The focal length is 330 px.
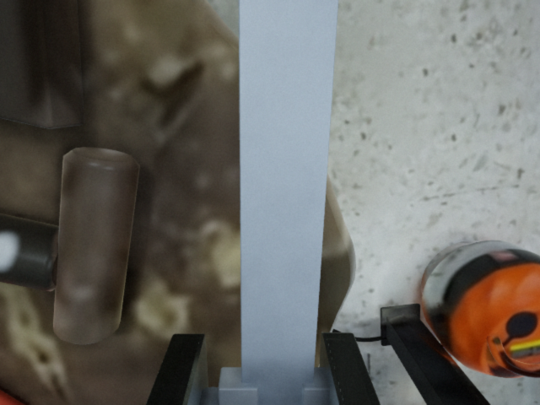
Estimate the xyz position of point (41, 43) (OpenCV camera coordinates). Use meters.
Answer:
(-0.057, -0.040, 0.082)

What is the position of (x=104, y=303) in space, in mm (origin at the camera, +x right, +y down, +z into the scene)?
(-53, 32, 104)

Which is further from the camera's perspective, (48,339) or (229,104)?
(48,339)

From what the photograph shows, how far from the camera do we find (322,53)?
5.5 cm

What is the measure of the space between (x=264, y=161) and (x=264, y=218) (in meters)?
0.011

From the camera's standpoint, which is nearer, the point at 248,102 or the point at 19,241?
the point at 248,102

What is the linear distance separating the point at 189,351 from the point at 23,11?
0.091m

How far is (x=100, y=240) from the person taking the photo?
0.097 metres

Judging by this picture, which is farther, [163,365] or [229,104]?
[229,104]

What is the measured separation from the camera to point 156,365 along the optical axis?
0.134 metres

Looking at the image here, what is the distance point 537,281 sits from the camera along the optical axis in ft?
1.416

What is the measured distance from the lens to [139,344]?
0.428ft

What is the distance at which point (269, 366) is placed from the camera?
0.072 m

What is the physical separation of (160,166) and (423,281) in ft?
1.864

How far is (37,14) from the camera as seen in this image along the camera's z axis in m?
0.080

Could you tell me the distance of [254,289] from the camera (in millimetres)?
67
